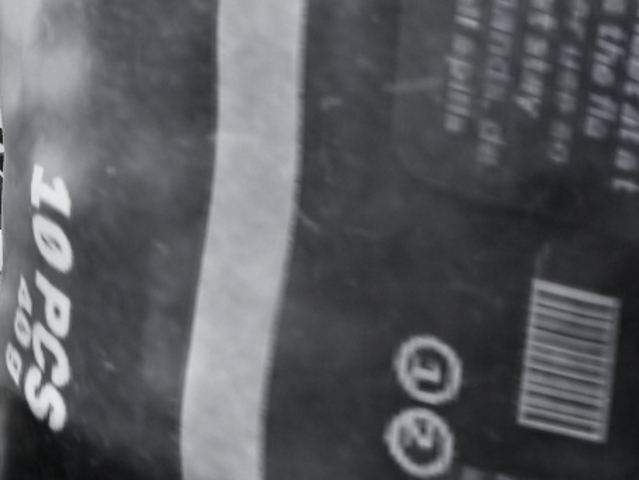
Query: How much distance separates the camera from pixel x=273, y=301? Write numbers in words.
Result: Ninety-six millimetres
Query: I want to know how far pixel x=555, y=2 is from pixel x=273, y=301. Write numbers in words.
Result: Thirty-one millimetres
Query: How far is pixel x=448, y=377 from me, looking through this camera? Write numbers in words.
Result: Ninety-four millimetres
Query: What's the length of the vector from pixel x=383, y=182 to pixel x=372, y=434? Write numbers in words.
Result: Nineteen millimetres
